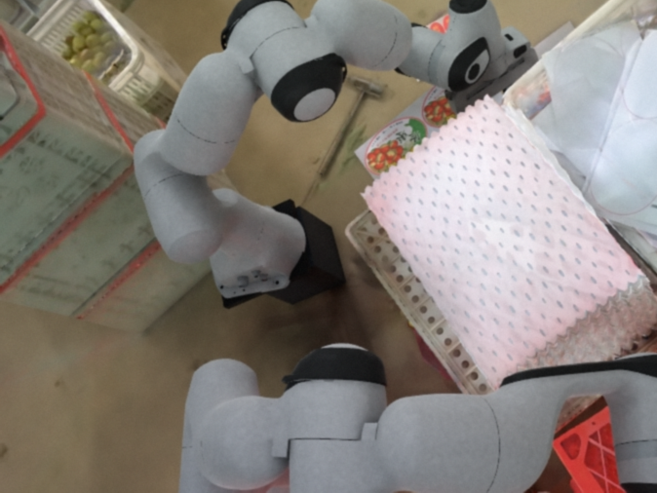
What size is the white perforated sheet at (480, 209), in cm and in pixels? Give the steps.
Actual size ≈ 36.3 cm
Edges: (428, 138), (567, 328)
Size in the image = √((567 − 428)² + (328 − 138)²) = 235 px
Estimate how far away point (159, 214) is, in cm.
122.2
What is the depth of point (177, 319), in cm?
182.9
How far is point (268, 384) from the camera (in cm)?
167.9
